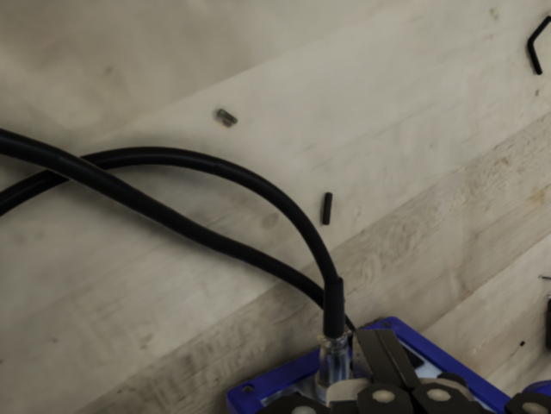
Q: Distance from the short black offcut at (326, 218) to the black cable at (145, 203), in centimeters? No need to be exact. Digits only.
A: 9
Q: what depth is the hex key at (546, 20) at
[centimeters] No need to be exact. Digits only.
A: 26
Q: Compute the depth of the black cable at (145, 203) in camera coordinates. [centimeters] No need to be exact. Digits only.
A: 16
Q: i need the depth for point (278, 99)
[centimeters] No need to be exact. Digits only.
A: 19
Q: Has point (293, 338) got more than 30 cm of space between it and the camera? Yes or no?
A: no
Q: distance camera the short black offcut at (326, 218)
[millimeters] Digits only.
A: 223
